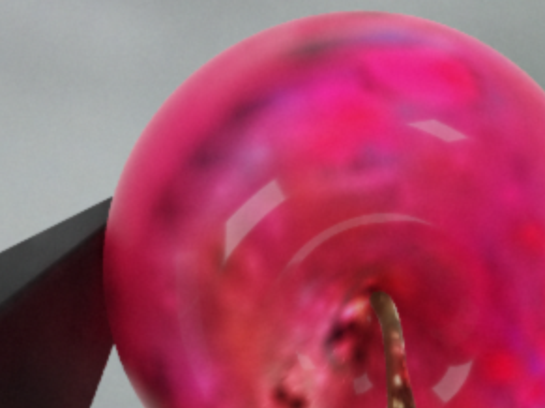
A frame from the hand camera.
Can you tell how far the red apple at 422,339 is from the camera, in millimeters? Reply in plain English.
The red apple at 422,339 appears at a camera distance of 77 mm.

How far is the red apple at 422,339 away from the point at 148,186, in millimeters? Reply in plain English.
The estimated distance from the point at 148,186 to the red apple at 422,339 is 42 mm.

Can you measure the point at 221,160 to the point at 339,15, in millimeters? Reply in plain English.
From the point at 221,160 to the point at 339,15 it is 30 mm.

